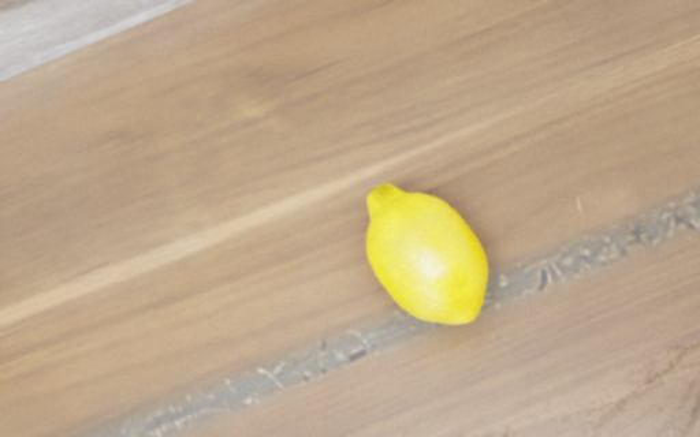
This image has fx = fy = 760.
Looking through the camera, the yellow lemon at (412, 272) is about 387 millimeters away.
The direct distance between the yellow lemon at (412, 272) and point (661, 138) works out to 176 millimeters.
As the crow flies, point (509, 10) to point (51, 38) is 309 millimeters.
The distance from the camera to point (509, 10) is 487 millimeters.
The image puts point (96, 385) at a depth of 452 millimeters.
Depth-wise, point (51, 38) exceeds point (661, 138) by 80 millimeters.
